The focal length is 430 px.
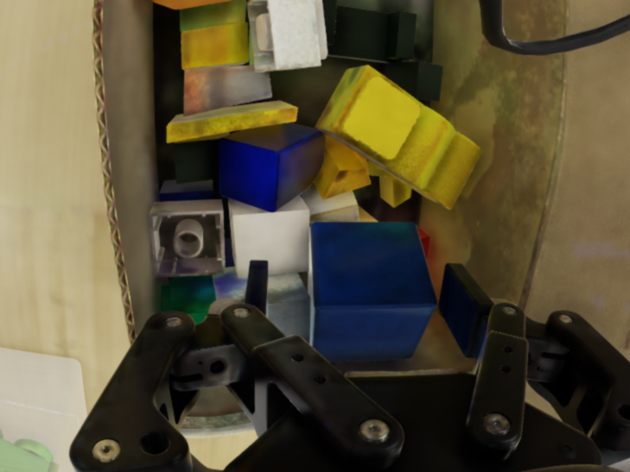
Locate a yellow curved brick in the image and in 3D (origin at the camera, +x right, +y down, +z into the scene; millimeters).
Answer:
(360, 110), at (18, -49, 162)

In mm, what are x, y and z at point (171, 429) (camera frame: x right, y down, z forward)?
(-28, 38, 74)

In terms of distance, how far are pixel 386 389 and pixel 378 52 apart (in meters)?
0.17

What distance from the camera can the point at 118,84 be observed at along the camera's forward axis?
120mm

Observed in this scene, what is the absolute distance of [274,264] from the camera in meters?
0.19

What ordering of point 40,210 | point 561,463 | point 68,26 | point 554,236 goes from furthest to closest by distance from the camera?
point 40,210
point 68,26
point 554,236
point 561,463

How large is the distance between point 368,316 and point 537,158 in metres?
0.09

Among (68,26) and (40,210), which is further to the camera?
(40,210)

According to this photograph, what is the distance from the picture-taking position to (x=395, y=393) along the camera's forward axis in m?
0.09

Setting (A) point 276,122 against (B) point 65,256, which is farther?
(B) point 65,256

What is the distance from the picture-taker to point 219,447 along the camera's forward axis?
0.30 metres

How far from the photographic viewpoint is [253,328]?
0.11 m

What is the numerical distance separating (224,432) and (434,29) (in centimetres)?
23.2

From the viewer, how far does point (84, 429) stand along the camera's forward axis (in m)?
0.07

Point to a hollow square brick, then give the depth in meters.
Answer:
(192, 232), 0.178 meters

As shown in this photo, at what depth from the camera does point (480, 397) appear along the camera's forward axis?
3.23 inches

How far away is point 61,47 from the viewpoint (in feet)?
0.58

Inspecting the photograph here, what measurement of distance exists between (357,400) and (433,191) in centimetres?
12.5

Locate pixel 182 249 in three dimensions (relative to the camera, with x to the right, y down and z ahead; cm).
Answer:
(-5.9, 0.6, 18.5)
